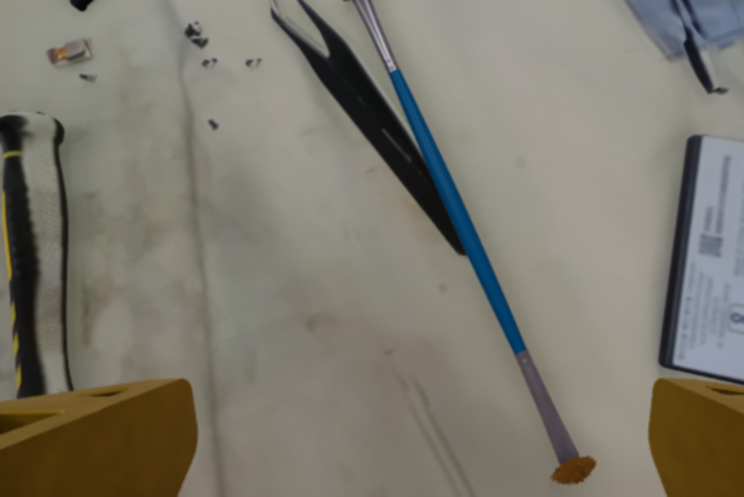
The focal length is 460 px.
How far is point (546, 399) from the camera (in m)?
0.130
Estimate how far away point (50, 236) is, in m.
0.142
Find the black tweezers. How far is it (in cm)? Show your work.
Position in the image: (415, 177)
Opposite edges: (359, 129), (393, 104)
Size in the image = √((393 - 359)² + (129 - 104)²) = 42 px
Real size ≈ 1.4 cm
Distance = focal length × real size / size in the image = 460 × 1.4 / 42 = 15.3 cm
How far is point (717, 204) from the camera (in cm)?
14.0
